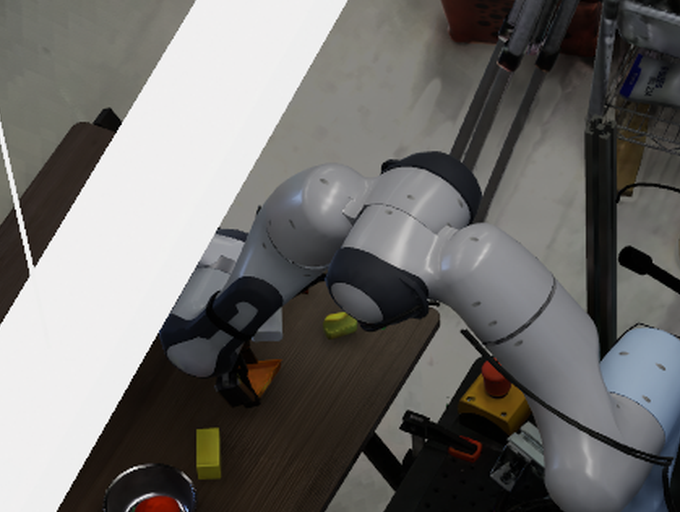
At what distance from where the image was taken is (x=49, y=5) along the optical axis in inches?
239.45

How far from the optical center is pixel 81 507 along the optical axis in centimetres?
456.3

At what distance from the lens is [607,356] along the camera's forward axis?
411.5 cm

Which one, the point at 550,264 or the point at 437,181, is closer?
the point at 437,181

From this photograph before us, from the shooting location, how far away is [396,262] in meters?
3.98

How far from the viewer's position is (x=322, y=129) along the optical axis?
586.4 cm

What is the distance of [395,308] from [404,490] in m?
0.61

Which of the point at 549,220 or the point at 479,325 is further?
the point at 549,220

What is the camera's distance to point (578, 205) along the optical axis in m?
5.72

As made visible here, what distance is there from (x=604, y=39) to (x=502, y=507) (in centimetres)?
125.6

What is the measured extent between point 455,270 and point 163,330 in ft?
1.66

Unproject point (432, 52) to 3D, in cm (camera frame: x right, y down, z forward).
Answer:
(15.3, -33.6, 595.1)

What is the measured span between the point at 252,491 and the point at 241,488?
0.02 meters

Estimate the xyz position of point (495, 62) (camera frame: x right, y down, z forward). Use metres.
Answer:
(0.236, -0.292, 5.442)

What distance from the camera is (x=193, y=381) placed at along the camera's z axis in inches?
184.15

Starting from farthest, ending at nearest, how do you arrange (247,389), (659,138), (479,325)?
1. (659,138)
2. (247,389)
3. (479,325)

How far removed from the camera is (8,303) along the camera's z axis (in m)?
4.62

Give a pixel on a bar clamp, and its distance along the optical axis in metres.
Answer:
(447, 438), 4.552 metres
